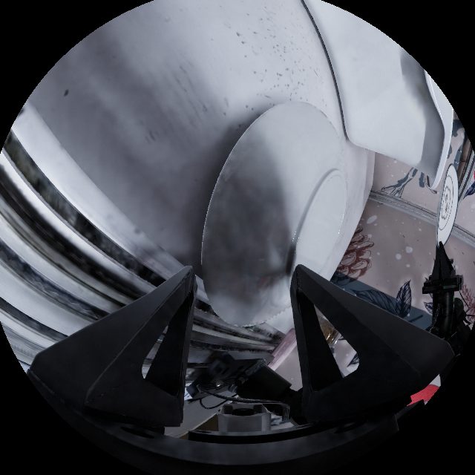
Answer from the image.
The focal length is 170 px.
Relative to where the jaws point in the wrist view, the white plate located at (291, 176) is 1.9 inches up.
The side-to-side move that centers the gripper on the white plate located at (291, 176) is 0.7 inches to the right.
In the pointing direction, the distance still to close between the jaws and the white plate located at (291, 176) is 0.3 inches.
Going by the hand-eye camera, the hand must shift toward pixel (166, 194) up.
